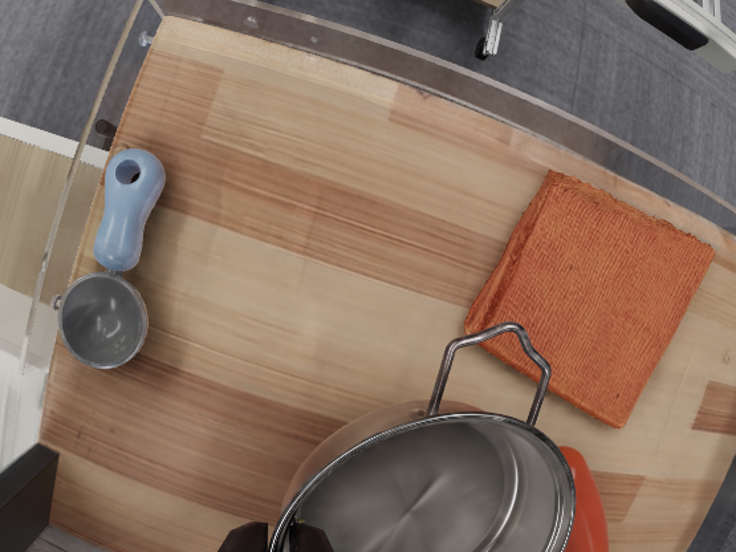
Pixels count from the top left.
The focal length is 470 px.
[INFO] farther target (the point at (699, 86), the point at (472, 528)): the point at (699, 86)
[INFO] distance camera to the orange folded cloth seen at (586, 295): 193 millimetres
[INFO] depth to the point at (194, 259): 174 millimetres
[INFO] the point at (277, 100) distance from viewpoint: 174 millimetres
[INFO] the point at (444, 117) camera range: 185 millimetres
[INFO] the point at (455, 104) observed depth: 185 millimetres
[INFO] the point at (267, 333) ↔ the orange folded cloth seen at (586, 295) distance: 137 millimetres
